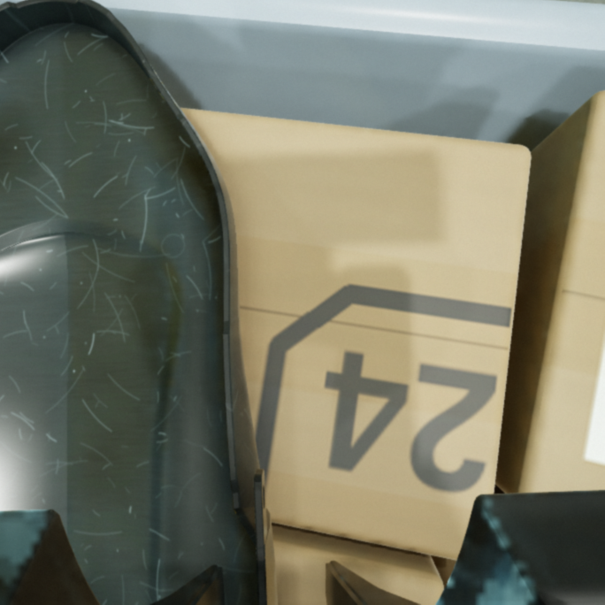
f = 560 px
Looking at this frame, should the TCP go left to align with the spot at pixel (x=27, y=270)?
Yes.
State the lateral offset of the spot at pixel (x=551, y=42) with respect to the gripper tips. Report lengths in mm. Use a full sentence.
The lateral shift required before the jaws line up with the spot at pixel (x=551, y=42) is 107 mm to the right.
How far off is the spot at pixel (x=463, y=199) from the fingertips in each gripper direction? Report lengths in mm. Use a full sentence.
The TCP reaches the spot at pixel (x=463, y=199) after a tool-frame translation of 67 mm to the right, 77 mm up and 84 mm forward.
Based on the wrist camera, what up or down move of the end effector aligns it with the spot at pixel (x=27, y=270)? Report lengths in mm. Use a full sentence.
In the gripper's frame, the spot at pixel (x=27, y=270)'s up/down displacement from the approach line is 53 mm up.
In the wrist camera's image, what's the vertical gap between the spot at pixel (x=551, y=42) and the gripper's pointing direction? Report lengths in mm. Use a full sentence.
Seen from the wrist camera, the spot at pixel (x=551, y=42) sits off the gripper axis vertically, at 128 mm up.
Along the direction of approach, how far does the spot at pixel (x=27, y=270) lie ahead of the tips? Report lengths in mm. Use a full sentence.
The gripper's remaining advance to be level with the spot at pixel (x=27, y=270) is 80 mm.
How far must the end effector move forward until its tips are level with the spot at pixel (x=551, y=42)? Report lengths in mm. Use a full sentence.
Projected onto the approach axis, the distance from the fingertips to the spot at pixel (x=551, y=42) comes to 121 mm.
